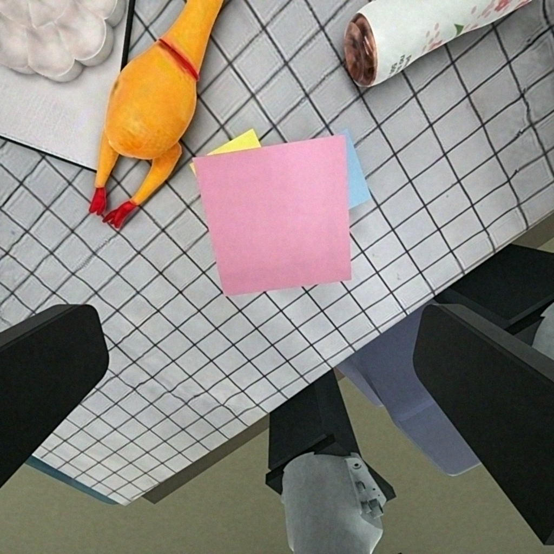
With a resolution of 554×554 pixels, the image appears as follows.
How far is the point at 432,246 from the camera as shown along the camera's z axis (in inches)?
13.43

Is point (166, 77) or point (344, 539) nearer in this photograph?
point (166, 77)

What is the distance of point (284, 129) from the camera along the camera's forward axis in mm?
293

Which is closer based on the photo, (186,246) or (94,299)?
(186,246)

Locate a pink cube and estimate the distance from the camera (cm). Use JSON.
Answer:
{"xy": [254, 230], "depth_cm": 12.4}

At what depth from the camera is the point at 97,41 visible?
0.259 m

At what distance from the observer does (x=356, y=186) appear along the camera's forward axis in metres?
0.249

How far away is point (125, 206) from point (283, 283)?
27.2cm

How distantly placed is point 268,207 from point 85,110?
312mm

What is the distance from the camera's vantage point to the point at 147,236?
1.097ft

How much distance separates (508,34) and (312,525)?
67.6 centimetres

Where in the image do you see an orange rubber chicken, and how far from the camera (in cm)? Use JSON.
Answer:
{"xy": [155, 114], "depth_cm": 23.7}

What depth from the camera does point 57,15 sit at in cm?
25.2

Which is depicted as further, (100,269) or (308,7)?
(100,269)

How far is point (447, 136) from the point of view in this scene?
0.297 meters

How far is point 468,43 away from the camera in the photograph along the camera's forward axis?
0.268m

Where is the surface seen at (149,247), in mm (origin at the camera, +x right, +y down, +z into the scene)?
(-176, -41, 340)

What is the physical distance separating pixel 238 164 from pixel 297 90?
23.4cm

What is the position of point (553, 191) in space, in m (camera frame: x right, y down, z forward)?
(0.358, -0.110, 0.319)
